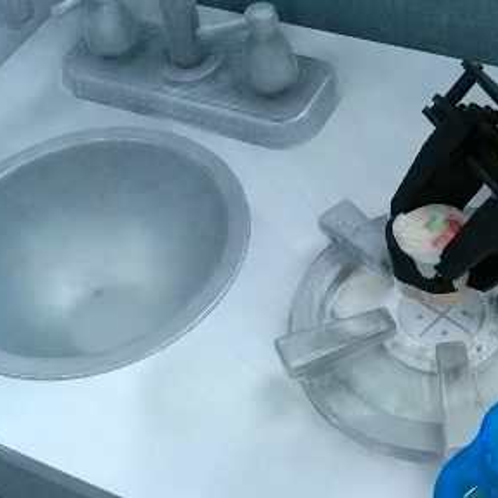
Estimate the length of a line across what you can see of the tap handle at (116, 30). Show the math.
True size ≈ 2.8 cm
Edge pixels: (85, 30), (137, 30)
Size in pixels = 137 - 85 = 52 px
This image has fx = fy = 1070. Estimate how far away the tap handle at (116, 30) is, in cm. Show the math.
Distance from the camera = focal length · true size / size in pixels = 1070 · 2.8 / 52 = 57.6 cm
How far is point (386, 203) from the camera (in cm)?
50.9
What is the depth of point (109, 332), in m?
0.552
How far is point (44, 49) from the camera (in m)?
0.625
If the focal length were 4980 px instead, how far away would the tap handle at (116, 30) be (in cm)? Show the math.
Distance from the camera = focal length · true size / size in pixels = 4980 · 2.8 / 52 = 268.2 cm
